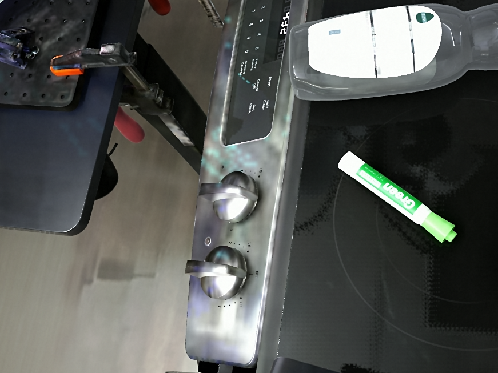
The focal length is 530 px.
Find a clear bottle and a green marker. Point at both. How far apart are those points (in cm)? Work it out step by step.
Clear bottle: at (403, 67), depth: about 46.2 cm
Green marker: at (355, 169), depth: about 47.6 cm
Offset in the image plane: about 9.8 cm
Depth offset = 47.6 - 46.2 = 1.4 cm
Total distance = sqrt(offset in the image plane^2 + depth offset^2) = sqrt(9.8^2 + 1.4^2) = 9.9 cm
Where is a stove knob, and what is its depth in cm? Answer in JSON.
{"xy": [235, 206], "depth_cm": 50.4}
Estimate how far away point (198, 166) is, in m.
1.153
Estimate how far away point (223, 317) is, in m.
0.497
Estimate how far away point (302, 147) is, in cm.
51.1
